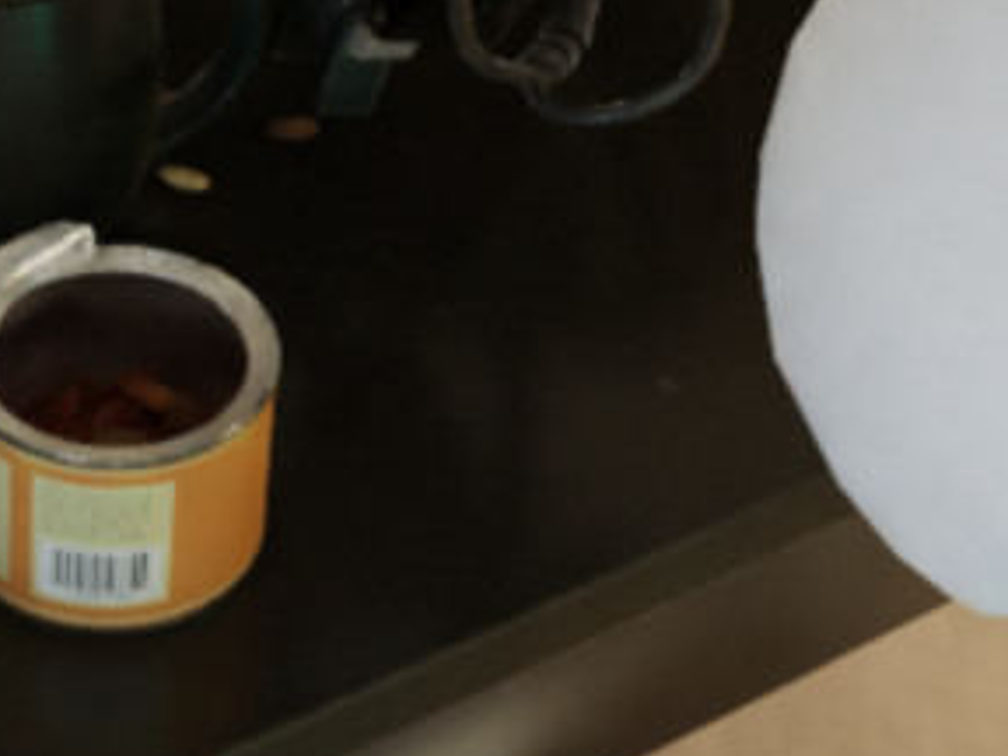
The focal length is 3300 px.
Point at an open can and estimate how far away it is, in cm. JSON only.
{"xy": [50, 288], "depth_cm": 88.7}
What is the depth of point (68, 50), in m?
0.899
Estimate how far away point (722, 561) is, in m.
0.927
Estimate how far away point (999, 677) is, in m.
1.922
